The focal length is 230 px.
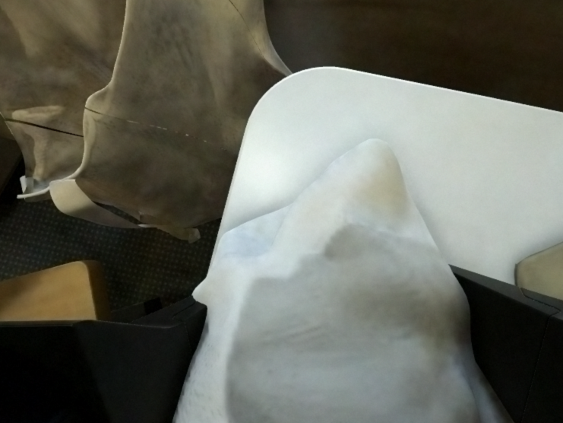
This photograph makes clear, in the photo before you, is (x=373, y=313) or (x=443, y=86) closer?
(x=373, y=313)

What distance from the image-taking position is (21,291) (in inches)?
15.97

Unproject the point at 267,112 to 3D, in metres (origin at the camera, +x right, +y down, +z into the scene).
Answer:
(-0.004, -0.053, 0.129)

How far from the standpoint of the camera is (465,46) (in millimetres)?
154

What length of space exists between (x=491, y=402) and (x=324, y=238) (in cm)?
7.4

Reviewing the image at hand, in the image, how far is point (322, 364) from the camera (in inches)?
1.86

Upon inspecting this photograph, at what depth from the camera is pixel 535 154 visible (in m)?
0.097

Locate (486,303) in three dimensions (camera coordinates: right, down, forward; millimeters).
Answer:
(66, 29, 59)

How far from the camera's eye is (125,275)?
121.3 centimetres

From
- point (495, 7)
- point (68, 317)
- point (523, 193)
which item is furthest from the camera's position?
point (68, 317)

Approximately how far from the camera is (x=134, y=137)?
0.204 metres

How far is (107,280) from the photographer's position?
1.227 meters

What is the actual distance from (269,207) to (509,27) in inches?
8.02

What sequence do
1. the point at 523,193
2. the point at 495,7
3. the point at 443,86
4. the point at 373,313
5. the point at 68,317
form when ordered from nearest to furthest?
the point at 373,313
the point at 523,193
the point at 495,7
the point at 443,86
the point at 68,317

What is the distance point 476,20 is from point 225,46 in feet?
0.564

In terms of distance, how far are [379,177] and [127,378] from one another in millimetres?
76

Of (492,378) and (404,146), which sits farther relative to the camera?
(404,146)

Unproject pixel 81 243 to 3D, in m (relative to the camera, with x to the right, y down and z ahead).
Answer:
(-0.907, 0.163, 1.277)

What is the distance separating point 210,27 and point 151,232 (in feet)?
3.977

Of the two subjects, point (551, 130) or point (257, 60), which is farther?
point (257, 60)

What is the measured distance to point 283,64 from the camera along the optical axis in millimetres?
184

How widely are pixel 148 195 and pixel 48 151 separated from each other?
13.3 centimetres

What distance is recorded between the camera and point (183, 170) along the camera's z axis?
0.249 meters
